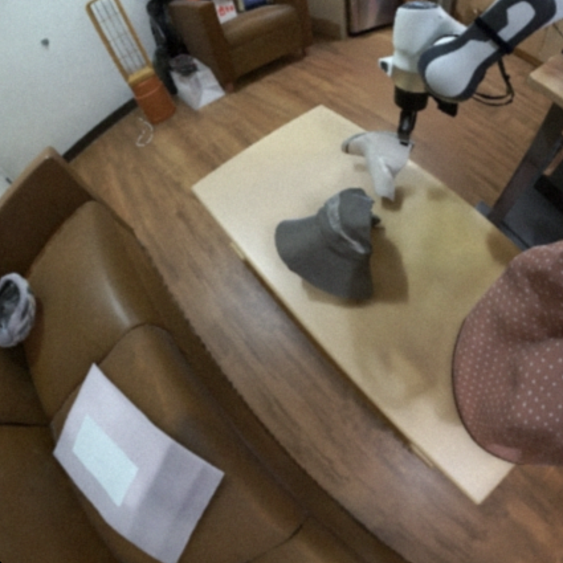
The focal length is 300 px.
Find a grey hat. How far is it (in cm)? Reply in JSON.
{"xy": [345, 268], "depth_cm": 53.9}
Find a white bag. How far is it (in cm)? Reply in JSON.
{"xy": [202, 85], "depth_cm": 161.2}
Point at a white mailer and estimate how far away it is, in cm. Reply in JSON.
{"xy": [155, 476], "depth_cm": 43.3}
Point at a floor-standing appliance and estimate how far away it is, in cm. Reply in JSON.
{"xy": [154, 100], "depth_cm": 154.8}
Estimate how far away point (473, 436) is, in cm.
43.8
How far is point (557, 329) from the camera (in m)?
0.295
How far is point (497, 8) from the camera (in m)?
0.218
